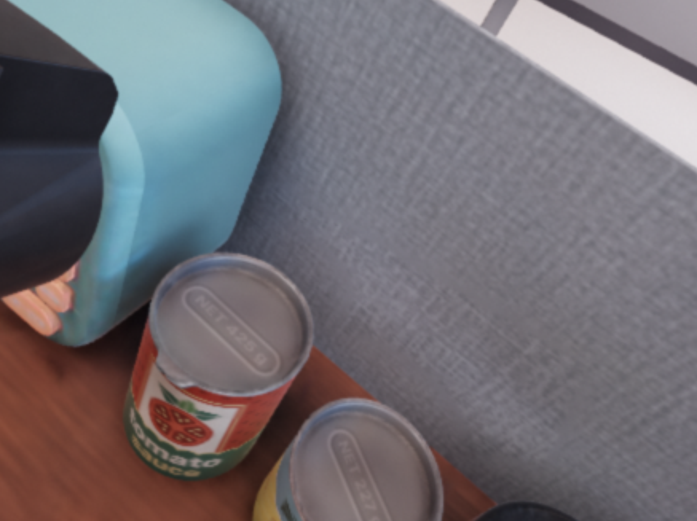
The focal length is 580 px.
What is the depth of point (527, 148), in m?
0.23
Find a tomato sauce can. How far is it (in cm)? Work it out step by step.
Pixel: (160, 445)
Opposite edges: (126, 394), (251, 447)
Apparent size = √((251 - 126)² + (447 - 394)²) = 136 px
Real size ≈ 5.9 cm
Depth = focal length · real size / apparent size = 580 · 5.9 / 136 = 25.2 cm
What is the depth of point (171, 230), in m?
0.25
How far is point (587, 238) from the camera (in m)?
0.23
